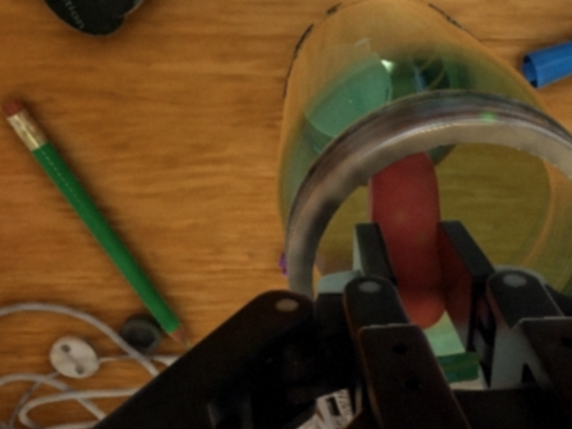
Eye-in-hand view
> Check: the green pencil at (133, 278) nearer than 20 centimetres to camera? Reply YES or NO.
NO
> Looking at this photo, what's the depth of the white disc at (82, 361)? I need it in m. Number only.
0.372
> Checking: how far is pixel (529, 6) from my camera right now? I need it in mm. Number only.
270
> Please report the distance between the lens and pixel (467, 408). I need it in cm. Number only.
8.9
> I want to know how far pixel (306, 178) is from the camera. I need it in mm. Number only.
147
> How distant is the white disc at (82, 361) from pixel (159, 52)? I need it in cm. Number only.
20.5
